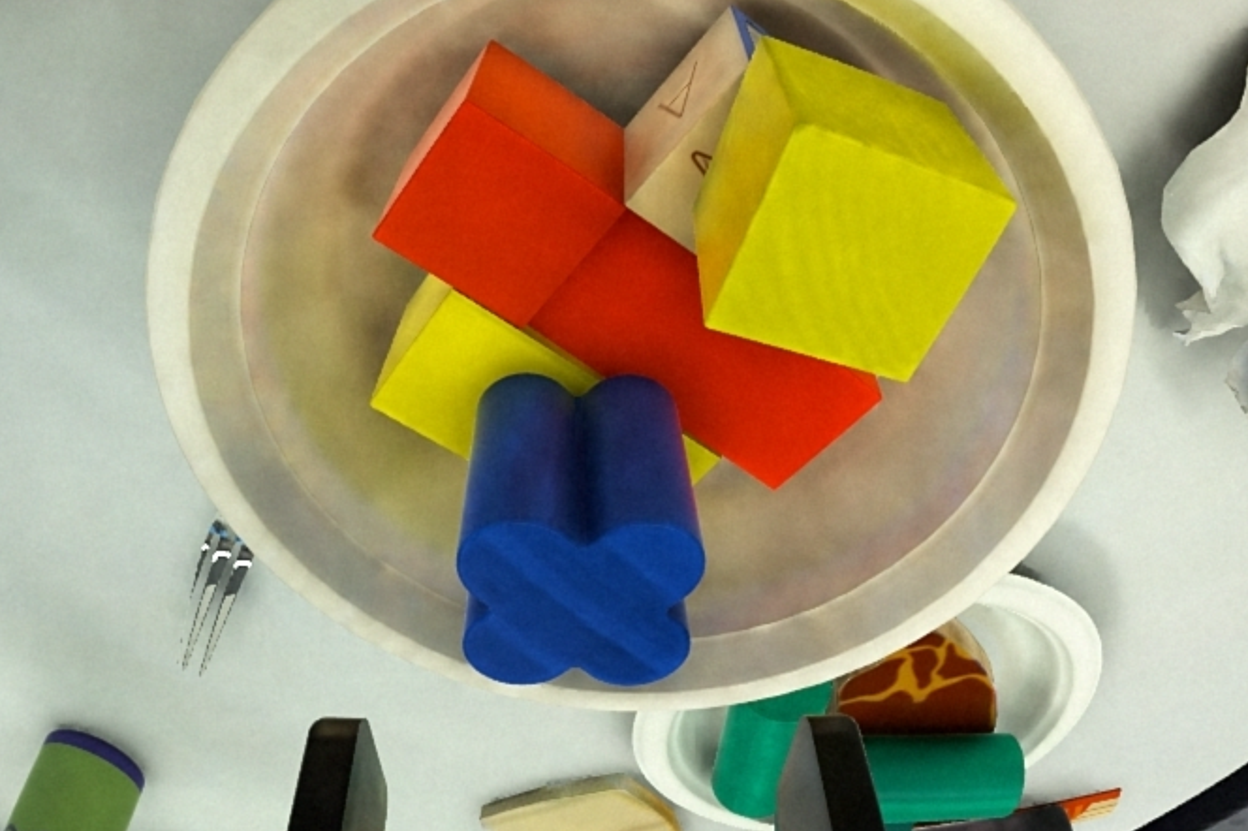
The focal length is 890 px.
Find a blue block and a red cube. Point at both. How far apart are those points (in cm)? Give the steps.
Blue block: pixel (611, 489), depth ≈ 12.7 cm
Red cube: pixel (515, 183), depth ≈ 13.0 cm
Offset across the image ≈ 4.8 cm
Depth offset = 13.0 - 12.7 = 0.3 cm
Straight-line distance = sqrt(offset across the image^2 + depth offset^2) = sqrt(4.8^2 + 0.3^2) = 4.8 cm
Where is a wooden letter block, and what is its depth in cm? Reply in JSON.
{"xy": [696, 89], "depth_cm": 13.0}
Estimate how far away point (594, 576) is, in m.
0.125
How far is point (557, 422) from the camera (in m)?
0.142
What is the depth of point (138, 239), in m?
0.187
